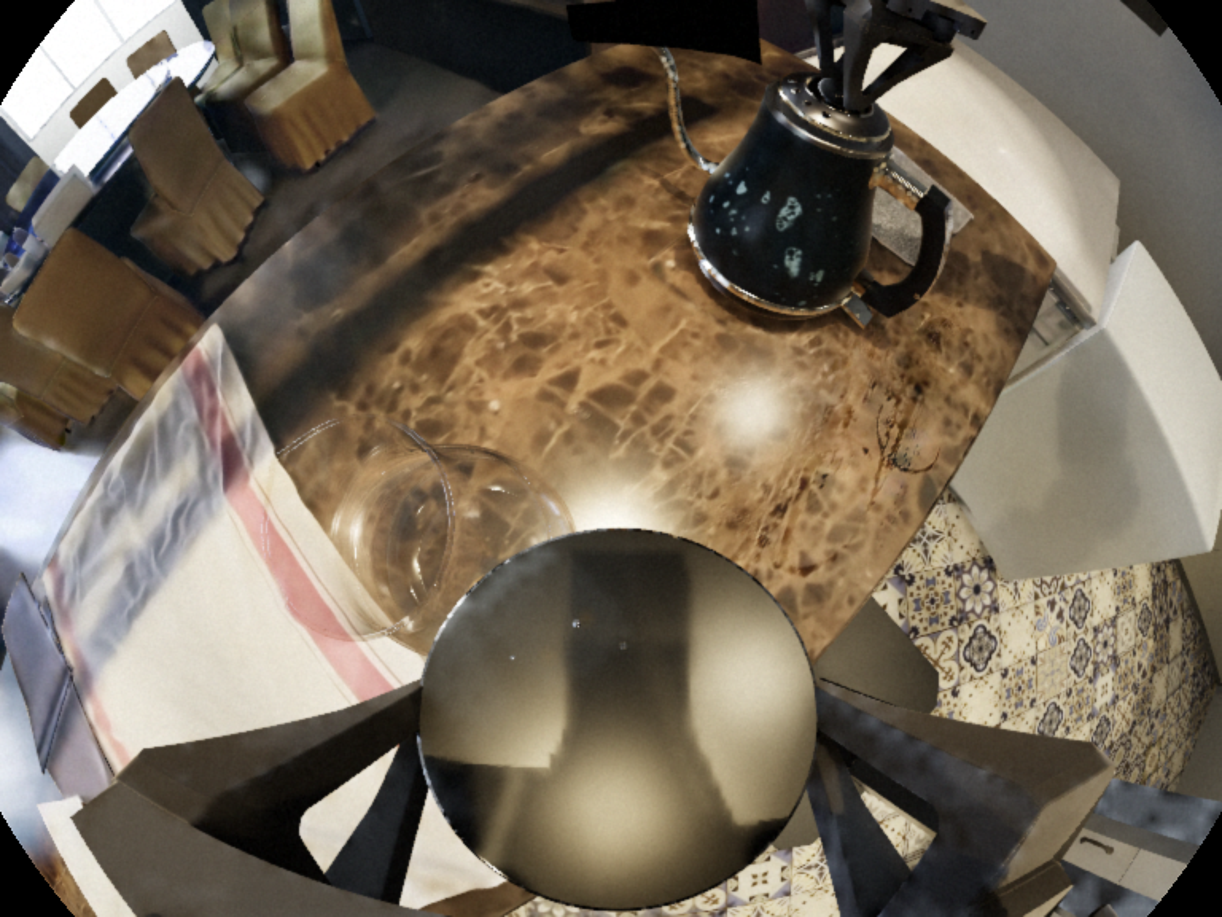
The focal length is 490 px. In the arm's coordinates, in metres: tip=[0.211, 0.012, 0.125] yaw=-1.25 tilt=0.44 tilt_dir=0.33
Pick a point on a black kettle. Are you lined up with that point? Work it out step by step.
Black kettle: pixel (788, 261)
Going straight down, the gripper lands at: (615, 628)
Offset right in the image ≈ 0.125 m
Offset up in the image ≈ 0.245 m
Image right, in the arm's axes = (cos(yaw), sin(yaw)) = (cos(-1.25), sin(-1.25)) = (0.315, -0.949)
Image up, in the arm's axes = (-sin(yaw), cos(yaw)) = (0.949, 0.315)
Move = offset right · image right + offset up · image up = 0.125 · (0.315, -0.949) + 0.245 · (0.949, 0.315) = (0.272, -0.041) m
New position = tip + move = (0.211, 0.012) + (0.272, -0.041) = (0.483, -0.029) m
Distance to move = √(0.272² + (-0.041)²) = 0.275 m
Lined up (within 0.02 m)? 0.275 ≥ 0.02, so no
